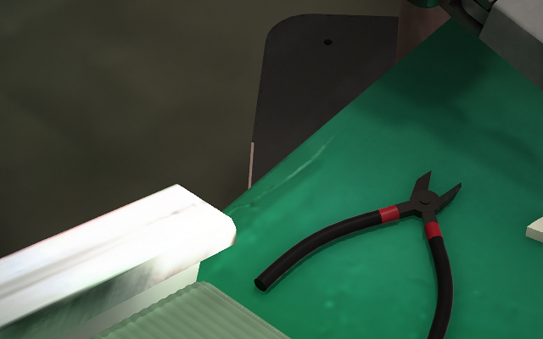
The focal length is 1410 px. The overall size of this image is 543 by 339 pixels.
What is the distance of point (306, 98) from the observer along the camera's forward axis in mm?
1781

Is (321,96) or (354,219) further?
(321,96)

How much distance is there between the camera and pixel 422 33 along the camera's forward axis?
1.514m

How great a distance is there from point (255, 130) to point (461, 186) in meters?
0.832

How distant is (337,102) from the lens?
177.7 centimetres

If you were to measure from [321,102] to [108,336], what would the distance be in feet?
3.582

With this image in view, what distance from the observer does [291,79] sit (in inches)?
71.13

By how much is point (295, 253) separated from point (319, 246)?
19 mm

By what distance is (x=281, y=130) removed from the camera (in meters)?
1.743

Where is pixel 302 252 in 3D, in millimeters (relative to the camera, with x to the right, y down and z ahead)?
(19, 52, 883)

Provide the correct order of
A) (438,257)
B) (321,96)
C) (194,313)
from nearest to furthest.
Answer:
(194,313), (438,257), (321,96)

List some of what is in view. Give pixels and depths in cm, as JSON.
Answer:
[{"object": "cutting pliers", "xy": [422, 205], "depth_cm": 90.9}]

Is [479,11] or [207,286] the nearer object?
[207,286]

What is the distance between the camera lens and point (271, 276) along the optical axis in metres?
0.868

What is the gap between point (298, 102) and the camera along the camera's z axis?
1777mm

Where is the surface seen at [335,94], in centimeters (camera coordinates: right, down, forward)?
(8.1, -9.5, 178.6)

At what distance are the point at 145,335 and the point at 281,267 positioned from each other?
0.176 metres

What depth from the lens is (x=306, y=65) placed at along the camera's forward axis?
1.824m
